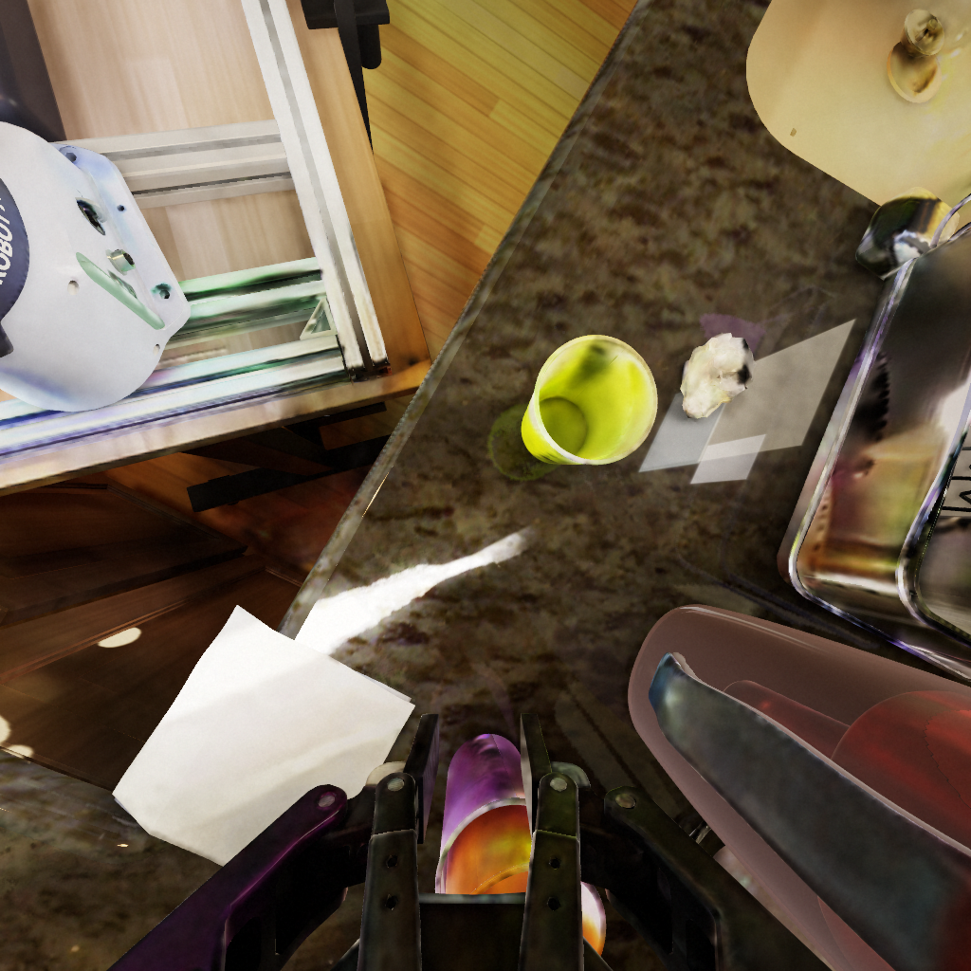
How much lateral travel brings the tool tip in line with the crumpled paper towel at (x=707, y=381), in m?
Right 0.182m

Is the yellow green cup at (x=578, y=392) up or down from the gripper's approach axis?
Up

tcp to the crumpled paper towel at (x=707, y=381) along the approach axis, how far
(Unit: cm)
14.7cm

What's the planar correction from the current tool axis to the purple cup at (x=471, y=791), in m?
Left 0.006m and down 0.082m

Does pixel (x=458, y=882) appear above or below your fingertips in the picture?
Below

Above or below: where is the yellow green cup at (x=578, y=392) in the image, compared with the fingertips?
Above

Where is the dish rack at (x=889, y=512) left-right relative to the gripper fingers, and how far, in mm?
Right 276mm

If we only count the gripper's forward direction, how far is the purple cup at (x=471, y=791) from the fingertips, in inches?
3.2in

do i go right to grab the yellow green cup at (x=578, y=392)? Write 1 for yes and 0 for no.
1

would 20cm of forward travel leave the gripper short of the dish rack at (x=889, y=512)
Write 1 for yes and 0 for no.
0

